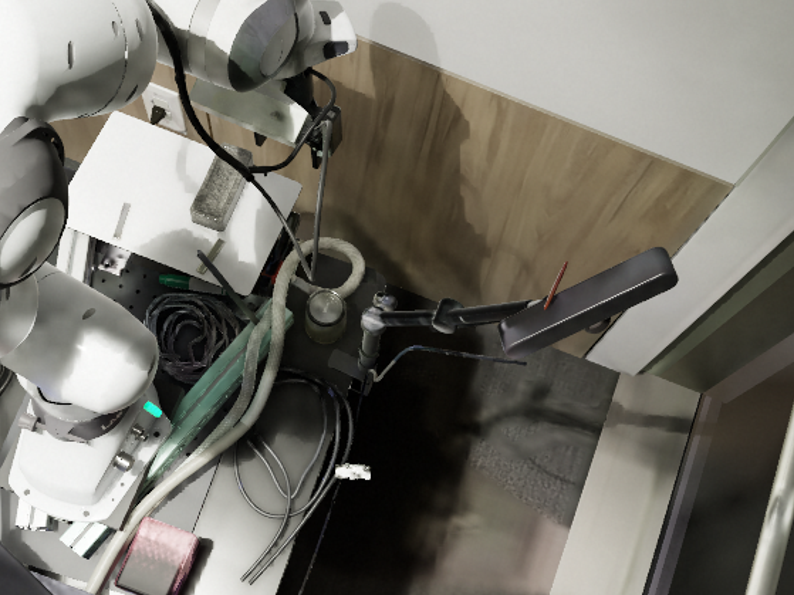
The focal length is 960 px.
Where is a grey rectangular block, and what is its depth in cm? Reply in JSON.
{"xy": [215, 193], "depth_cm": 136.7}
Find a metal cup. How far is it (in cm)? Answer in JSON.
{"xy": [330, 303], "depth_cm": 135.7}
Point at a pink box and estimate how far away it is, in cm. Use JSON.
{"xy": [149, 572], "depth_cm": 121.4}
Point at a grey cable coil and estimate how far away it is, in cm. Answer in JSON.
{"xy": [188, 377], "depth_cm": 134.1}
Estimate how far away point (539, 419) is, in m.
2.32
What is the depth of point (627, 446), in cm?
232.5
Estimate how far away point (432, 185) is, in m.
1.84
